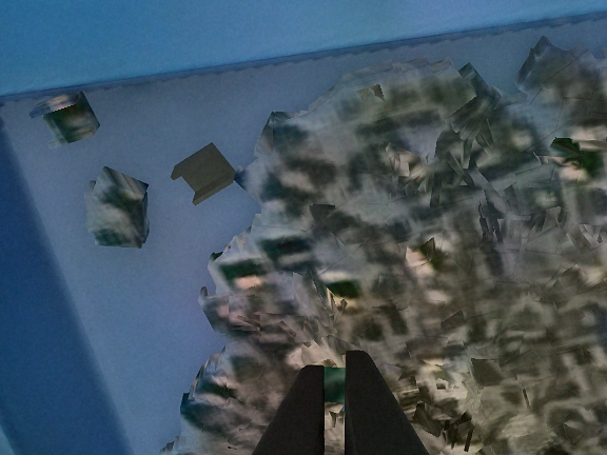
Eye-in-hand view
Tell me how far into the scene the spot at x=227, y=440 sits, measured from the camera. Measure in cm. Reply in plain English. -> The spot at x=227, y=440 appears at a camera distance of 13.1 cm.
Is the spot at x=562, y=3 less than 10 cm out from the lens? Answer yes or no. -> Yes
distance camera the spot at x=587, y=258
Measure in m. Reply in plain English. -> Relative to the camera, the spot at x=587, y=258 sits at a depth of 0.107 m.
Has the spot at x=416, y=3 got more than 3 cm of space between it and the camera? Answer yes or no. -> Yes
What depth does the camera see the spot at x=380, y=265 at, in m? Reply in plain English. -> Relative to the camera, the spot at x=380, y=265 sits at a depth of 0.110 m.
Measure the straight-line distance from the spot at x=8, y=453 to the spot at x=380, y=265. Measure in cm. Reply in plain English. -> The estimated distance from the spot at x=380, y=265 to the spot at x=8, y=453 is 6.2 cm.
